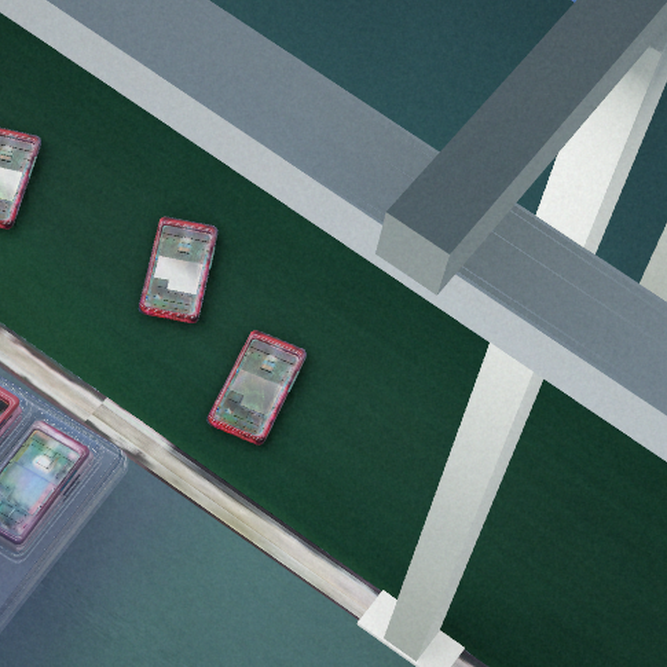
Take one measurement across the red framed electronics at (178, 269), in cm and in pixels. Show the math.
True size ≈ 6.5 cm
Endpoints: (148, 262), (207, 276)
Apparent size = sqrt((207 - 148)^2 + (276 - 262)^2) = 61 px
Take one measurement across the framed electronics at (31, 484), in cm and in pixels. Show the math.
True size ≈ 6.5 cm
Endpoints: (2, 462), (54, 501)
Apparent size = sqrt((54 - 2)^2 + (501 - 462)^2) = 65 px
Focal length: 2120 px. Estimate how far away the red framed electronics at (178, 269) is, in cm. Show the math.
Distance from the camera = focal length * true size / apparent size = 2120 * 6.5 / 61 = 225.9 cm
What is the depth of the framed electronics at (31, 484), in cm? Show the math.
Distance from the camera = focal length * true size / apparent size = 2120 * 6.5 / 65 = 212.0 cm
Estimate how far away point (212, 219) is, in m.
2.330
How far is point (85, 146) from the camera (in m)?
2.351
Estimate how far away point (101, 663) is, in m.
2.032
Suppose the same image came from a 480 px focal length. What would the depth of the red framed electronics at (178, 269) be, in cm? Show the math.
Distance from the camera = focal length * true size / apparent size = 480 * 6.5 / 61 = 51.1 cm
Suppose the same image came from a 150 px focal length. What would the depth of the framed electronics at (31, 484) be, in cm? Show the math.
Distance from the camera = focal length * true size / apparent size = 150 * 6.5 / 65 = 15.0 cm
